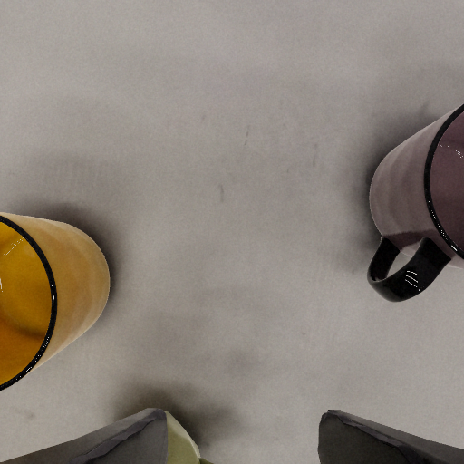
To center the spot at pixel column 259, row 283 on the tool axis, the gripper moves 1.7 centimeters right and 6.2 centimeters down.
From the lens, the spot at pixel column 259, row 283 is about 26.0 centimeters away.
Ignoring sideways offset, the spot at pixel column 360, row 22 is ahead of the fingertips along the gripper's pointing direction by 22.9 centimeters.
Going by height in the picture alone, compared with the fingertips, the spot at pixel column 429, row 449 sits lower.
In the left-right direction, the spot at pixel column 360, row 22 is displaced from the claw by 8.7 centimeters right.
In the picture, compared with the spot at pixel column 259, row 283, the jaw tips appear lower.
